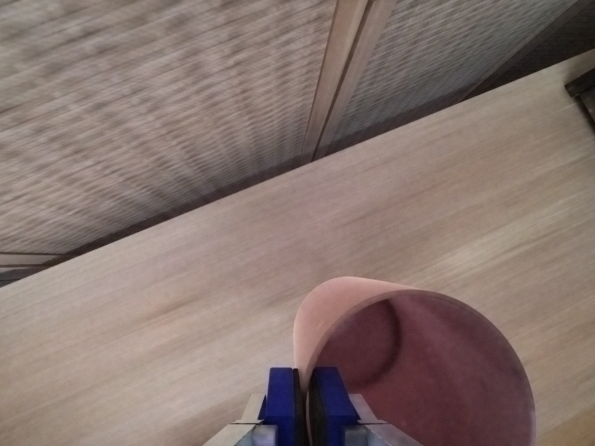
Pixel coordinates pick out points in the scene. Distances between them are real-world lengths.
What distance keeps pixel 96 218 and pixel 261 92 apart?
231 millimetres

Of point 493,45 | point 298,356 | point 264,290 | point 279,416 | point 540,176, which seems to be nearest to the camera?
point 279,416

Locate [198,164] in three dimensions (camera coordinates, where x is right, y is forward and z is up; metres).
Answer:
(-0.110, 0.285, 0.064)

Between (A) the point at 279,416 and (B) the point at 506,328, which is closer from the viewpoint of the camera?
(A) the point at 279,416

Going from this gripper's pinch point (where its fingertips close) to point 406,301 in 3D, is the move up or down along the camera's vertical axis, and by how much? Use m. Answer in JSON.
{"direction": "up", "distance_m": 0.021}

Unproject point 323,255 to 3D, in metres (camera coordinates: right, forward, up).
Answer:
(0.028, 0.289, -0.035)

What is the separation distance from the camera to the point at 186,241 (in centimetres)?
28.0

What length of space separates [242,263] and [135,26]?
210 mm

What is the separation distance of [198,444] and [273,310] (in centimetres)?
14.6

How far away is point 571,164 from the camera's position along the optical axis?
12.87 inches

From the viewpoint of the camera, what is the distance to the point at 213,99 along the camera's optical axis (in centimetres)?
20.0

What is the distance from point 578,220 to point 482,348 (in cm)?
33.1

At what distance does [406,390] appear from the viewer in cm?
15.7

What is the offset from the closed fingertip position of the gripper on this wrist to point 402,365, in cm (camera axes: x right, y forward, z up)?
(6.5, 6.8, -2.5)

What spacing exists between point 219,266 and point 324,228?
0.121 meters

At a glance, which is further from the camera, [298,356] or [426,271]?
[426,271]

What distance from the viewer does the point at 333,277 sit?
28.7 cm

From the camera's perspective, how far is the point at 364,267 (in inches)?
11.45

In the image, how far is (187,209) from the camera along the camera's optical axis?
1.308 ft

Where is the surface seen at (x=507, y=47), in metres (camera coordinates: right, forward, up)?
(0.326, 0.421, 0.275)

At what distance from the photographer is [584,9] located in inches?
15.53

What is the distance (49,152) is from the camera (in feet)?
0.555

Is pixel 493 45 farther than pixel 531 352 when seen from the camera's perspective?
Yes

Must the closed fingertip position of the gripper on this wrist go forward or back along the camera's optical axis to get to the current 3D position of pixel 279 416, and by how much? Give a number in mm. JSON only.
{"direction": "back", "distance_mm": 33}

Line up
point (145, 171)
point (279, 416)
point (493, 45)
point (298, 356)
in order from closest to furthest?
point (279, 416)
point (298, 356)
point (145, 171)
point (493, 45)

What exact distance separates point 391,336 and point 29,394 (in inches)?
13.64

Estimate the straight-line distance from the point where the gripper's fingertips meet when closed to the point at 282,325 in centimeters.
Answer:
17.6
